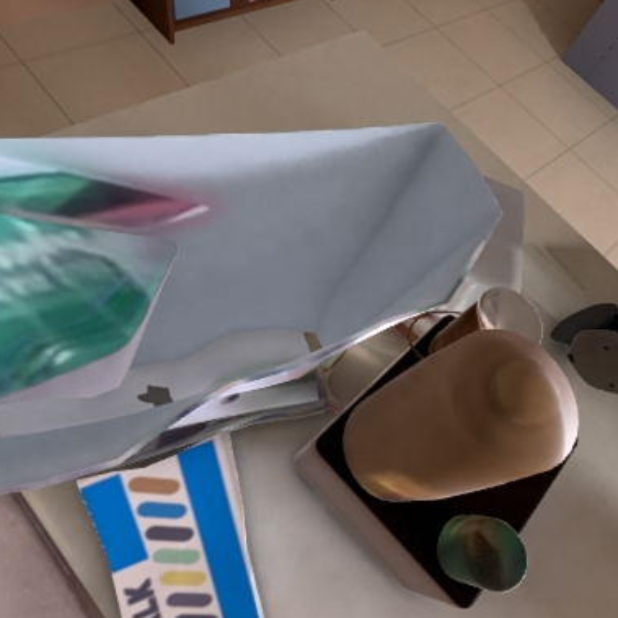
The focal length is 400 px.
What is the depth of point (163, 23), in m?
1.54
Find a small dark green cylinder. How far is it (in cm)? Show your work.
Location: (460, 545)
Opposite edges: (472, 585), (493, 518)
Apparent size = √((493 - 472)² + (585 - 518)²) = 70 px
Real size ≈ 3.6 cm
Distance from the camera = focal length × real size / apparent size = 400 × 3.6 / 70 = 20.6 cm
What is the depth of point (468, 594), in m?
0.23
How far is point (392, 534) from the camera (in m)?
0.24
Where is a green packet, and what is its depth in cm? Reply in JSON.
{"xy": [33, 292], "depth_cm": 11.2}
